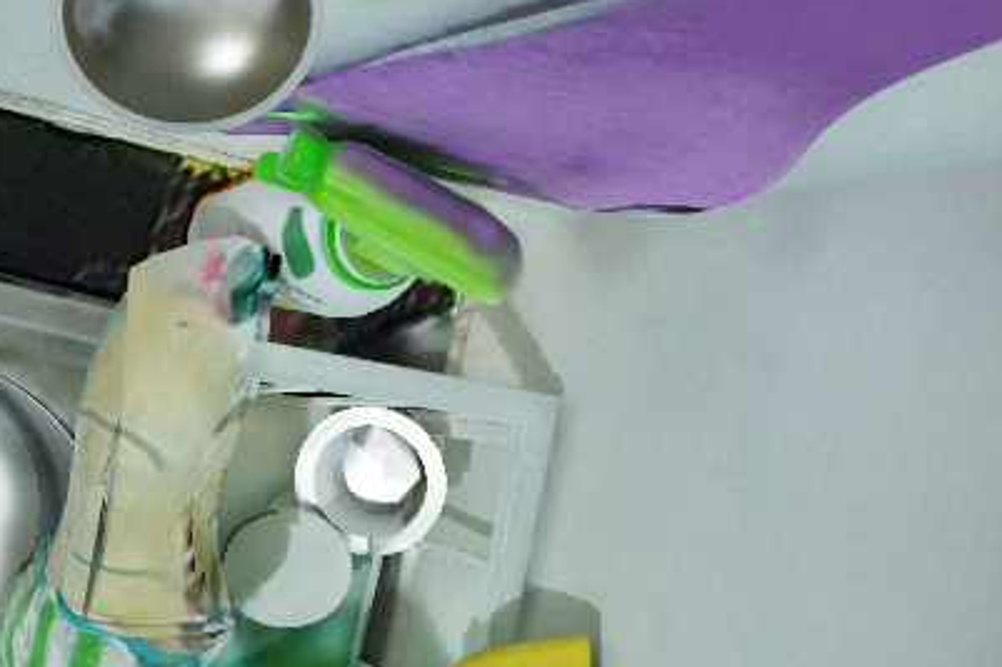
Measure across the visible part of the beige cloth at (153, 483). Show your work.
True span ≈ 15.0 cm
Edges: (134, 624), (188, 242)
Span in the image = √((188 - 134)² + (624 - 242)²) = 386 px
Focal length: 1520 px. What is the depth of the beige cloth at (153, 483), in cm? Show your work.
Distance from the camera = focal length · true span / span in the image = 1520 · 15.0 / 386 = 59.1 cm
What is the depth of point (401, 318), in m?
0.747
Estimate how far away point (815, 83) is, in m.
0.350
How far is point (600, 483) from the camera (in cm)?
60.3
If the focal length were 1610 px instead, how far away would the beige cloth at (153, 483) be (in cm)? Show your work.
Distance from the camera = focal length · true span / span in the image = 1610 · 15.0 / 386 = 62.6 cm
